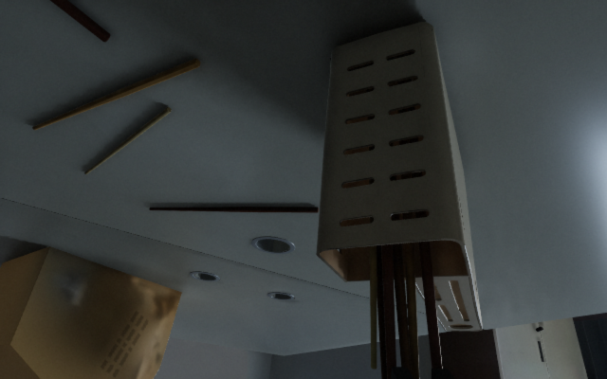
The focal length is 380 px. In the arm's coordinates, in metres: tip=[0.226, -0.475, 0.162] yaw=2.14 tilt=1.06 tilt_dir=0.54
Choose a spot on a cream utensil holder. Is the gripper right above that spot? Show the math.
Cream utensil holder: at (340, 139)
Where the gripper would land: (409, 220)
Gap right in the image ~ -0.045 m
Gap up in the image ~ 0.025 m
Image right, in the arm's axes = (cos(yaw), sin(yaw)) = (cos(2.14), sin(2.14)) = (-0.539, 0.842)
Image up, in the arm's axes = (-sin(yaw), cos(yaw)) = (-0.842, -0.539)
Move = gap right * image right + gap up * image up = -0.045 * (-0.539, 0.842) + 0.025 * (-0.842, -0.539) = (0.003, -0.051) m
Goal = tip + move = (0.226, -0.475) + (0.003, -0.051) = (0.229, -0.526) m
Length of the move = sqrt(0.003**2 + (-0.051)**2) = 0.051 m
Lined up (within 0.02 m)? 0.051 >= 0.02, so no
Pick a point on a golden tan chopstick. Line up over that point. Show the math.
Golden tan chopstick: at (161, 78)
Where the gripper would land: (409, 220)
Gap right in the image ~ -0.198 m
Gap up in the image ~ -0.016 m (measured parallel to the ground, though from here the point appears above the landing spot)
Image right, in the arm's axes = (cos(yaw), sin(yaw)) = (cos(2.14), sin(2.14)) = (-0.539, 0.842)
Image up, in the arm's axes = (-sin(yaw), cos(yaw)) = (-0.842, -0.539)
Move = gap right * image right + gap up * image up = -0.198 * (-0.539, 0.842) + (-0.016) * (-0.842, -0.539) = (0.120, -0.158) m
Goal = tip + move = (0.226, -0.475) + (0.120, -0.158) = (0.346, -0.633) m
Length of the move = sqrt(0.120**2 + (-0.158)**2) = 0.198 m
Lined up before the move (within 0.02 m)? 0.198 >= 0.02, so no
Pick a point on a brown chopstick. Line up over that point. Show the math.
Brown chopstick: at (239, 209)
Where the gripper would land: (409, 220)
Gap right in the image ~ -0.173 m
Gap up in the image ~ -0.256 m (measured parallel to the ground, though from here the point appears above the landing spot)
Image right, in the arm's axes = (cos(yaw), sin(yaw)) = (cos(2.14), sin(2.14)) = (-0.539, 0.842)
Image up, in the arm's axes = (-sin(yaw), cos(yaw)) = (-0.842, -0.539)
Move = gap right * image right + gap up * image up = -0.173 * (-0.539, 0.842) + (-0.256) * (-0.842, -0.539) = (0.309, -0.008) m
Goal = tip + move = (0.226, -0.475) + (0.309, -0.008) = (0.535, -0.483) m
Length of the move = sqrt(0.309**2 + (-0.008)**2) = 0.309 m
Lined up before the move (within 0.02 m)? 0.309 >= 0.02, so no
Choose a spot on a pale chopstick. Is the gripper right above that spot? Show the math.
Pale chopstick: at (142, 130)
Where the gripper would land: (409, 220)
Gap right in the image ~ -0.246 m
Gap up in the image ~ -0.091 m (measured parallel to the ground, though from here the point appears above the landing spot)
Image right, in the arm's axes = (cos(yaw), sin(yaw)) = (cos(2.14), sin(2.14)) = (-0.539, 0.842)
Image up, in the arm's axes = (-sin(yaw), cos(yaw)) = (-0.842, -0.539)
Move = gap right * image right + gap up * image up = -0.246 * (-0.539, 0.842) + (-0.091) * (-0.842, -0.539) = (0.209, -0.158) m
Goal = tip + move = (0.226, -0.475) + (0.209, -0.158) = (0.435, -0.633) m
Length of the move = sqrt(0.209**2 + (-0.158)**2) = 0.262 m
Lined up (within 0.02 m)? 0.262 >= 0.02, so no
